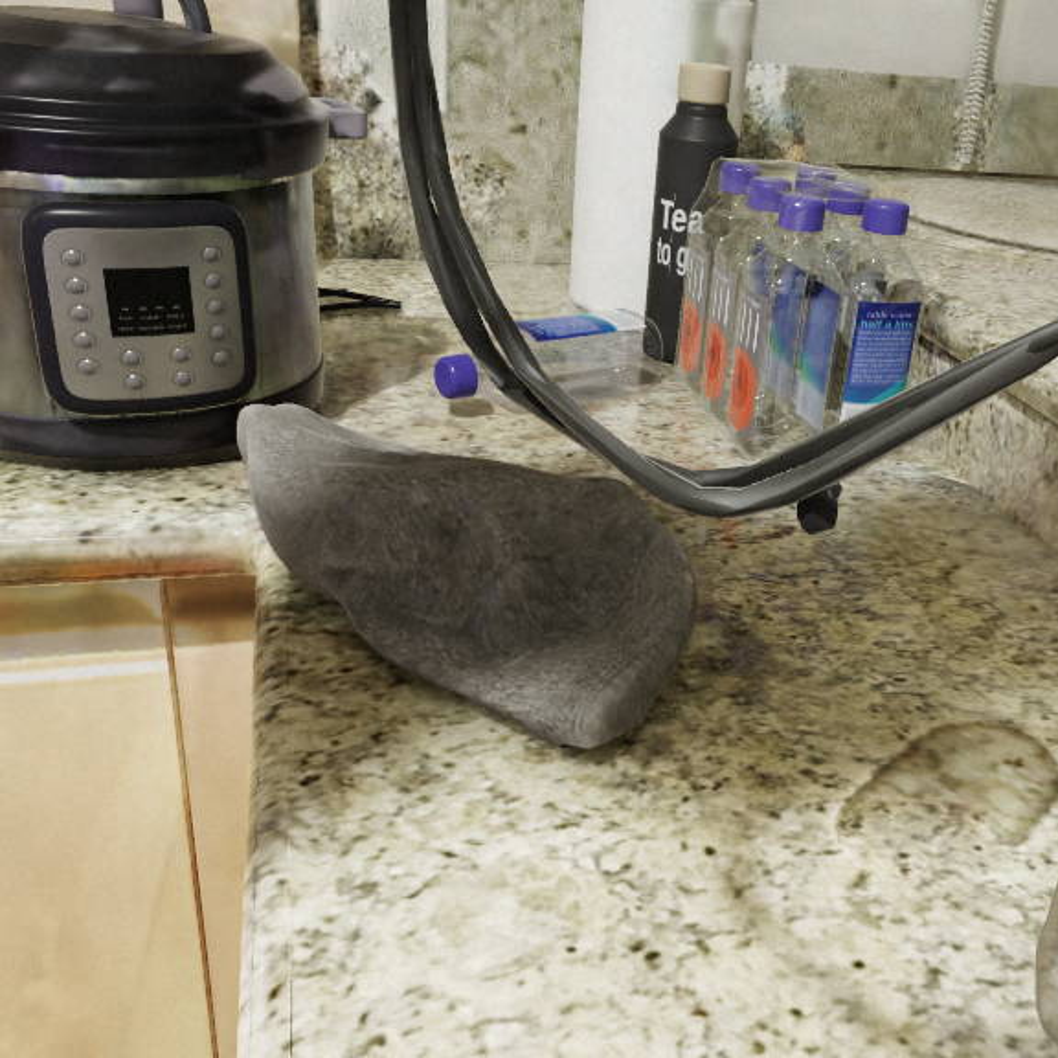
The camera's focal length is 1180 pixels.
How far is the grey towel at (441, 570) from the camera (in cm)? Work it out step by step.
Physical size: about 10.9 cm
Opposite edges: (393, 664), (500, 459)
Apparent size = sqrt((500 - 393)^2 + (664 - 459)^2) = 231 px
Distance from the camera = focal length * physical size / apparent size = 1180 * 10.9 / 231 = 55.7 cm
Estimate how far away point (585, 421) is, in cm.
21.8
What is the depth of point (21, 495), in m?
0.678
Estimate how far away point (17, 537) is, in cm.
64.2
